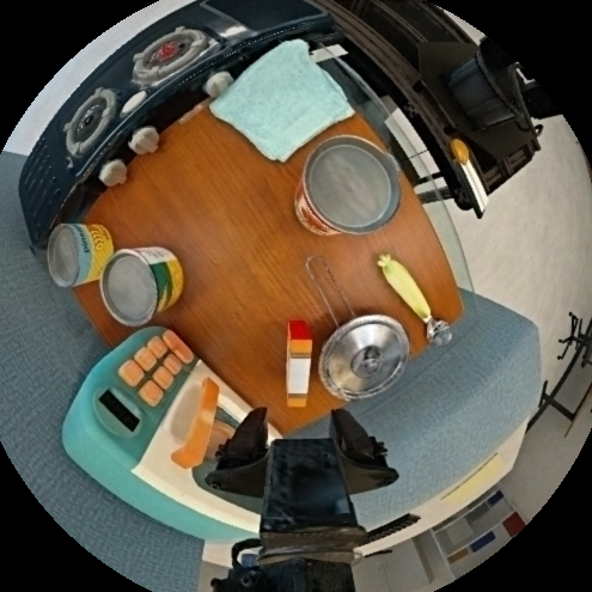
Tell me the distance from the viewpoint to the tomato sauce can at (331,189).
A. 9 centimeters
B. 13 centimeters
C. 6 centimeters
D. 19 centimeters
-> B.
Depth-wise, pixel (188,334) or pixel (306,113): which comes first?
A. pixel (306,113)
B. pixel (188,334)
-> A.
How far does the camera sit from the silver cookware at (362,342)?
A. 21 centimeters
B. 13 centimeters
-> A.
How much is the distance from the silver cookware at (362,342) to the light aqua folded cloth at (279,92)?
A. 16 centimeters
B. 26 centimeters
-> B.
Need depth of the light aqua folded cloth at (279,92) from the camera.
A. 22 centimeters
B. 16 centimeters
-> B.
Please tell me the depth of pixel (49,316) as seen from the camera.
A. 11 centimeters
B. 15 centimeters
-> B.
Along the viewing direction, how far away is pixel (410,292)?
A. 21 centimeters
B. 43 centimeters
-> A.
Give me the depth of pixel (269,140).
A. 9 centimeters
B. 18 centimeters
-> B.
